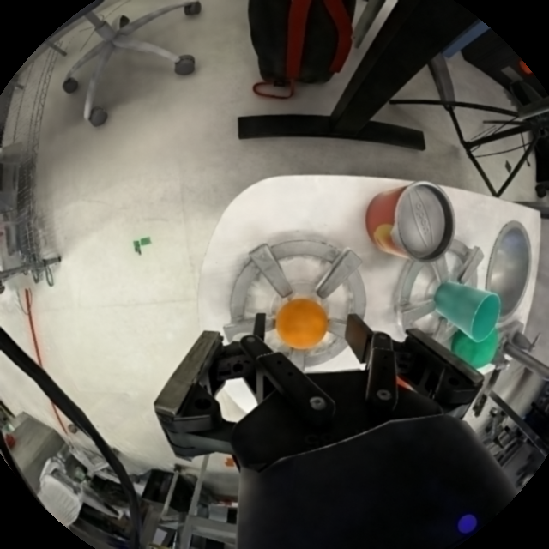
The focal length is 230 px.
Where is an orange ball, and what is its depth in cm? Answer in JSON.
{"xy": [311, 321], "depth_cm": 16.4}
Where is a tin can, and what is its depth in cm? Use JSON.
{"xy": [377, 225], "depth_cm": 17.6}
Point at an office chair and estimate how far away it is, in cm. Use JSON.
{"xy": [186, 61], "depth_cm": 44.5}
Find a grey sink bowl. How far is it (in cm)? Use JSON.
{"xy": [511, 292], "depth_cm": 24.5}
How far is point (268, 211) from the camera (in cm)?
19.7
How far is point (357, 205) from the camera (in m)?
0.196
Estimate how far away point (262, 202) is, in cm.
19.5
